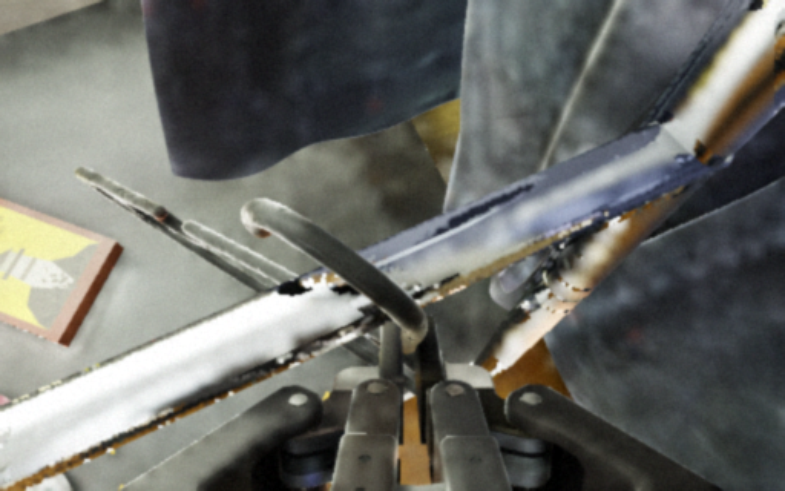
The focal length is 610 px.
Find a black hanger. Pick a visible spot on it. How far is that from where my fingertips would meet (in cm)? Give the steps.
Where the fingertips would meet: at (409, 344), depth ~ 19.8 cm
Black hanger: at (405, 312), depth ~ 14.1 cm
Forward = object depth - fingertip depth = 14.1 - 19.8 = -5.7 cm
Right of the fingertips ~ -0.2 cm
Down from the fingertips ~ -1.6 cm
Total distance = sqrt(forward**2 + right**2 + down**2) = sqrt((-5.7)**2 + (-0.2)**2 + (-1.6)**2) = 5.9 cm
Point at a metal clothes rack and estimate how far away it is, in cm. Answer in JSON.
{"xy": [652, 180], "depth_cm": 16.4}
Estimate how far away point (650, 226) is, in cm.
20.8
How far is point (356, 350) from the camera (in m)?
0.358
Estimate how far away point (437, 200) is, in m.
0.627
